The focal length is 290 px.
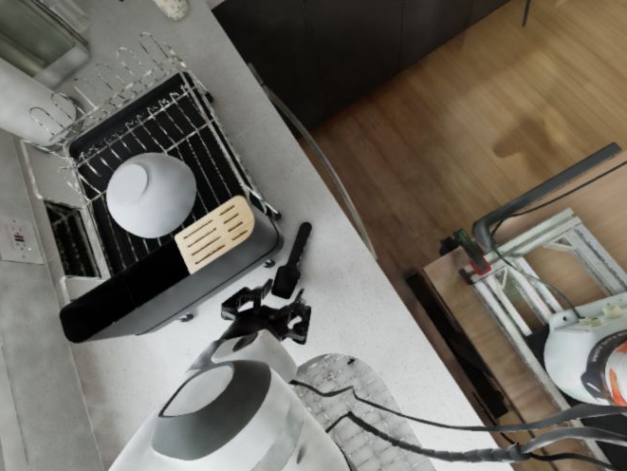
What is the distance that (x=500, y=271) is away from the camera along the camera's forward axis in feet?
1.944

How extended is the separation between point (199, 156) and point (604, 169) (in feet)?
2.875

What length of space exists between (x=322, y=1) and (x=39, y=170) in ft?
3.212

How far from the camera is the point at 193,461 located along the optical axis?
0.672 feet

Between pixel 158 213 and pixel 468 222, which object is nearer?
pixel 158 213

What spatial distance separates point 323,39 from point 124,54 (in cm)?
68.1

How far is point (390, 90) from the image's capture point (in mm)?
1605

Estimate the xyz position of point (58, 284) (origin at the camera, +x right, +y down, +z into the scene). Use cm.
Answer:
(-56.0, 10.8, 68.0)

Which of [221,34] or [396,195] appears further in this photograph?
[396,195]

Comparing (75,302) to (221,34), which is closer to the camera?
(75,302)

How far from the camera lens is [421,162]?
1473mm

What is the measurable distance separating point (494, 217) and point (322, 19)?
92.2 centimetres

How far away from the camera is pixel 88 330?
444 millimetres

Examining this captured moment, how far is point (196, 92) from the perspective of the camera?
645 mm

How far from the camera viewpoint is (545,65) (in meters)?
1.429

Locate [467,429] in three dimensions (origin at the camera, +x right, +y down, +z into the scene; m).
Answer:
(0.162, 0.203, 0.295)

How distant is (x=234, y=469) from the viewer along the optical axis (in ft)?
0.666
